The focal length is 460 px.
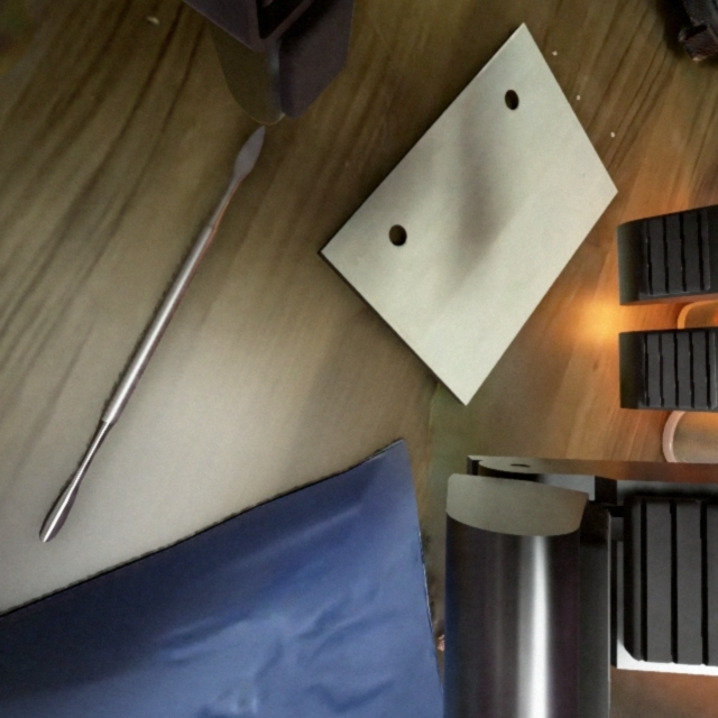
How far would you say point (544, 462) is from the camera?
0.075 meters

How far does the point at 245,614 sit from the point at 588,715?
0.161 m

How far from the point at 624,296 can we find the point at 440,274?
9.3 centimetres

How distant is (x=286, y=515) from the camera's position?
189mm

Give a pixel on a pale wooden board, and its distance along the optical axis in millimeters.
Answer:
(512, 180), 227 millimeters

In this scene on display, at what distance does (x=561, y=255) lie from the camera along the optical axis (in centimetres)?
24.7

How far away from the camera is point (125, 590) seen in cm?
16.4

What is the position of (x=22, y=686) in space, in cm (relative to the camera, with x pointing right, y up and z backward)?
(-10.9, -10.6, -14.9)

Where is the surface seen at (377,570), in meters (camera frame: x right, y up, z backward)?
(0.008, -0.094, -0.205)

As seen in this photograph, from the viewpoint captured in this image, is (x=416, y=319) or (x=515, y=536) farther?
(x=416, y=319)

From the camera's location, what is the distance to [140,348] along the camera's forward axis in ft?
0.526

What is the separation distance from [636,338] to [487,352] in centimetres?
9.9

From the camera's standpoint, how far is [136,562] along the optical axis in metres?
0.169

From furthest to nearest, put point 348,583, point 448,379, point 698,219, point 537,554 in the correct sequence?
point 448,379 > point 348,583 > point 698,219 > point 537,554

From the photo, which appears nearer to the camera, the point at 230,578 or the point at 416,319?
the point at 230,578

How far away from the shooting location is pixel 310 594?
0.616 ft

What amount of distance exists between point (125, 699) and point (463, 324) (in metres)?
0.198

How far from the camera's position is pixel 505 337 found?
23.4cm
